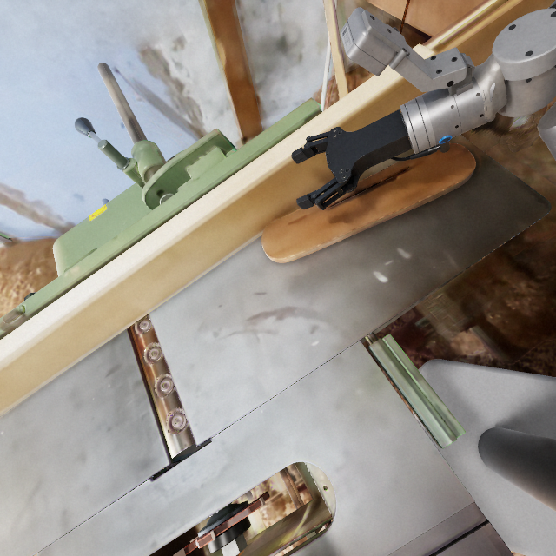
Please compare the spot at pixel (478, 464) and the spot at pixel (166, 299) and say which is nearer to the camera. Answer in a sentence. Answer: The spot at pixel (166, 299) is closer to the camera.
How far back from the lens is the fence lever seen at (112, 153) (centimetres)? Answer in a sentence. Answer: The fence lever seen at (112, 153) sits about 59.1 centimetres away.
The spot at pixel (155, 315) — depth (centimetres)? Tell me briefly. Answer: 60.9 centimetres, roughly.
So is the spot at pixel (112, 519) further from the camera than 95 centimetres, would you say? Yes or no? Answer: No.
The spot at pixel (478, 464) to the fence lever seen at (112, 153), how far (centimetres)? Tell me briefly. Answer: About 123.5 centimetres.
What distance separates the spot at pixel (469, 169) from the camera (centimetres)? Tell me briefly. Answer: Approximately 50.6 centimetres.
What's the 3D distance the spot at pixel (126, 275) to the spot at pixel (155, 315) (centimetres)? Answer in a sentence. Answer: The distance is about 13.0 centimetres.
